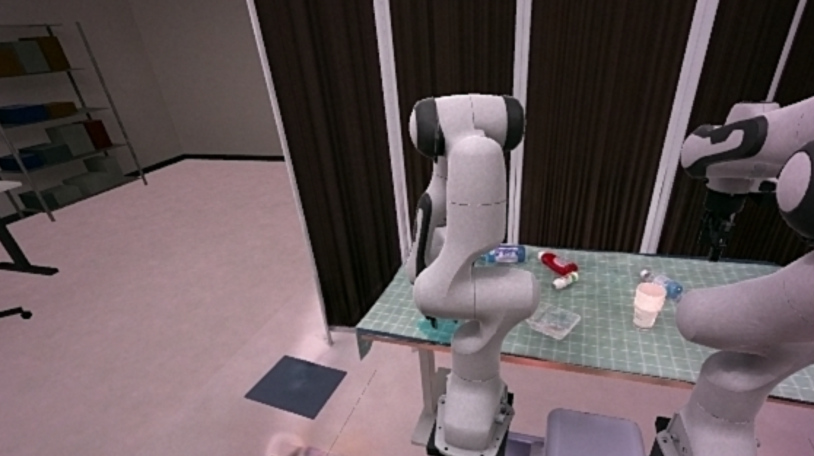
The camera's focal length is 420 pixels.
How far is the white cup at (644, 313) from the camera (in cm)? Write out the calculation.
Real size ≈ 14.3 cm
Endpoints: (639, 329), (654, 284)
Size in pixels = √((654 − 639)² + (329 − 284)²) = 47 px
Distance = focal length × real size / size in pixels = 420 × 14.3 / 47 = 127.8 cm
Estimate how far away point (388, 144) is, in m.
1.755
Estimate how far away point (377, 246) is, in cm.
203.2
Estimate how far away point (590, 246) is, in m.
2.020
